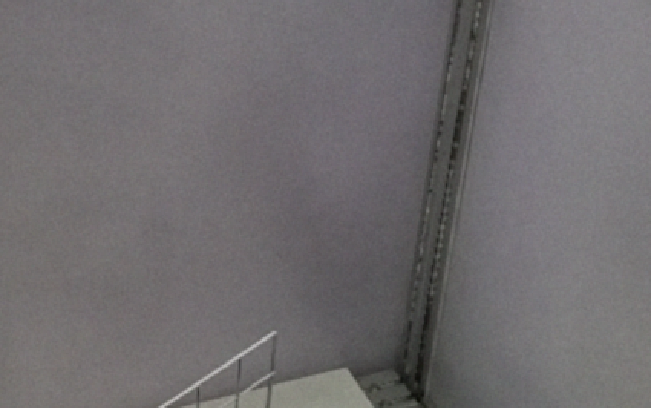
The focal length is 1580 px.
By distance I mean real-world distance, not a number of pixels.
Q1. What is the Euclidean distance between the point at (345, 31) and the point at (276, 49)?
A1. about 0.08m

Q2. Quick check: how far is the point at (549, 401) from the point at (77, 263)?
A2. about 0.53m

Q3. Please tell me the depth of the point at (276, 49) as seen from the camera.
A3. about 1.62m

Q4. Depth of the point at (379, 213) from the viewer?
A4. about 1.82m

Q5. Find the depth of the point at (345, 31).
A5. about 1.65m

Q6. At what distance from the camera does the point at (261, 11) appear?
A6. about 1.59m

